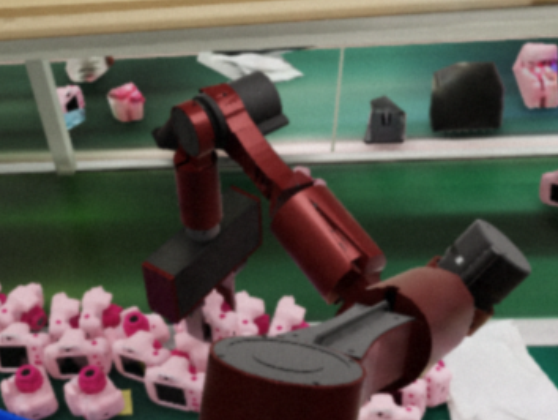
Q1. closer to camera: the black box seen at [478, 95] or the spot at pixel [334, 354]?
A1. Of the black box seen at [478, 95] and the spot at pixel [334, 354], the one in front from the camera's view is the spot at pixel [334, 354].

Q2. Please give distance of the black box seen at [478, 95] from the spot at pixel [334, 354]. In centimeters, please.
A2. The Euclidean distance from the black box seen at [478, 95] to the spot at pixel [334, 354] measures 118.1 centimeters.

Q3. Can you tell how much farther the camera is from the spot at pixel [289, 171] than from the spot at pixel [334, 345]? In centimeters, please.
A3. The extra depth of the spot at pixel [289, 171] over the spot at pixel [334, 345] is 40.3 centimeters.

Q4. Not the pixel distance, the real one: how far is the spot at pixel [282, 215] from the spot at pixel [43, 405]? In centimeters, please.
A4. Measured in 3D, the distance from the spot at pixel [282, 215] to the spot at pixel [43, 405] is 49.3 centimeters.

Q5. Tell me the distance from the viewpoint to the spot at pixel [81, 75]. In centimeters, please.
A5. The spot at pixel [81, 75] has a depth from the camera of 200.3 centimeters.

